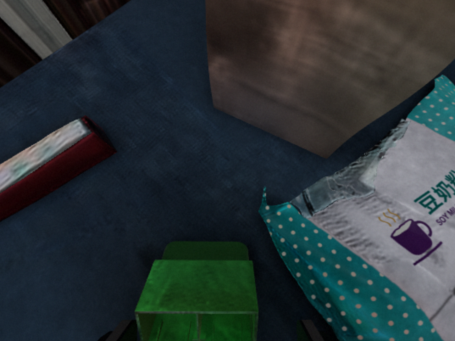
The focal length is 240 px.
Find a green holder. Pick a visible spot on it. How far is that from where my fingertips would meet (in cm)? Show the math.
Where the fingertips would meet: at (217, 331), depth ≈ 13.4 cm
Green holder: at (177, 325), depth ≈ 14.6 cm
Forward = object depth - fingertip depth = 14.6 - 13.4 = 1.2 cm
Right of the fingertips ≈ -2.5 cm
Down from the fingertips ≈ 0.4 cm
Straight-line distance = sqrt(forward^2 + right^2 + down^2) = sqrt(1.2^2 + (-2.5)^2 + 0.4^2) = 2.8 cm
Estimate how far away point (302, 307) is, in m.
0.175
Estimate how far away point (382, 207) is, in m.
0.167
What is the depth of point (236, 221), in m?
0.194
